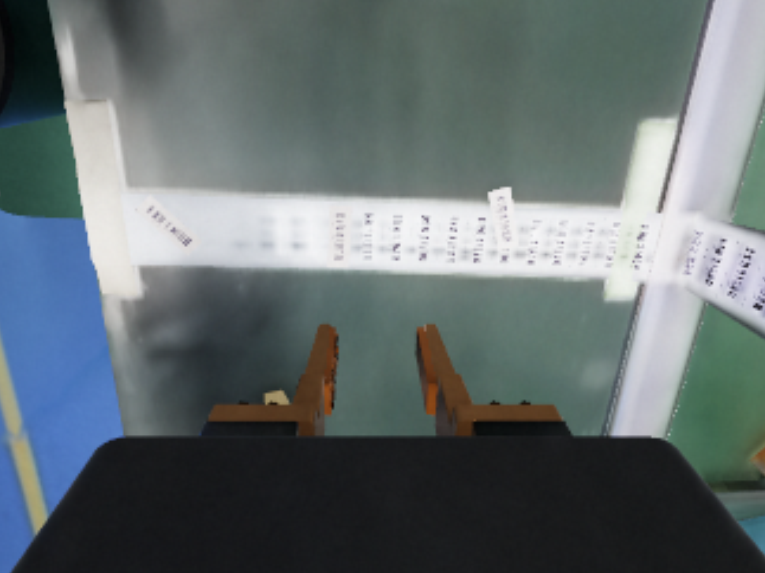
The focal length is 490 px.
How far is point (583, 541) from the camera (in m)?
0.09
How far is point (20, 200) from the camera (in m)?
0.72
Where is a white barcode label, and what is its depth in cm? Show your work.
Location: (169, 223)
Edges: (142, 202), (195, 248)
Span in the image = √((195 − 142)² + (248 − 202)²) = 70 px
True span ≈ 3.3 cm
Distance from the camera = focal length × true span ÷ span in the image = 490 × 3.3 ÷ 70 = 23.1 cm
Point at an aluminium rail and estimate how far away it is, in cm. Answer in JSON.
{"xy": [725, 126], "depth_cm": 24.2}
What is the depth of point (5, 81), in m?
0.28
